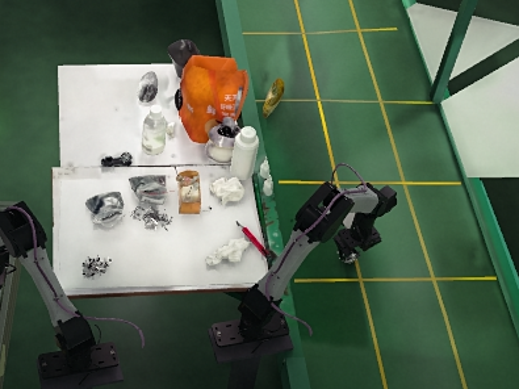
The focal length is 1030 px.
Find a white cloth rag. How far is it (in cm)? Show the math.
Location: (231, 252)
Endpoints: (213, 265), (247, 241)
Apparent size = sqrt((247 - 213)**2 + (265 - 241)**2) = 42 px
Physical size ~ 12.2 cm
Distance = focal length * physical size / apparent size = 1030 * 12.2 / 42 = 299.2 cm
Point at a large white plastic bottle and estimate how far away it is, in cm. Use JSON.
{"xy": [246, 168], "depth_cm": 304.2}
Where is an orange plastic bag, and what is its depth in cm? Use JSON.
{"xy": [225, 86], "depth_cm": 307.9}
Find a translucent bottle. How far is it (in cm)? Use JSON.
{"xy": [153, 129], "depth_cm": 304.4}
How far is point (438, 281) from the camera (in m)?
2.951
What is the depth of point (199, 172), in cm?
309.3
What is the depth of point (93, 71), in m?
3.314
